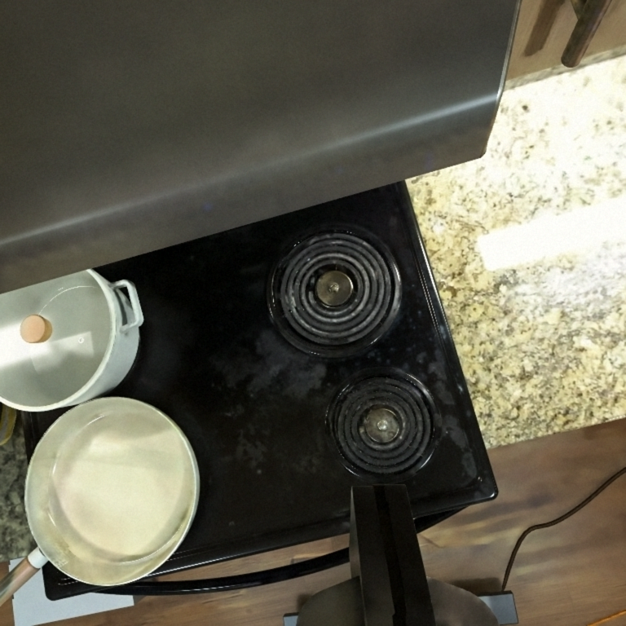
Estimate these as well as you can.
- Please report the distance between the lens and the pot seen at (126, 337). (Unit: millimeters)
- ~907mm
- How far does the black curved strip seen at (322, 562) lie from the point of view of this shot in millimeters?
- ~940mm
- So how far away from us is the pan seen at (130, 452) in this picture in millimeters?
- ~937mm
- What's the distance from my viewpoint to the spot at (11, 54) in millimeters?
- ~153mm
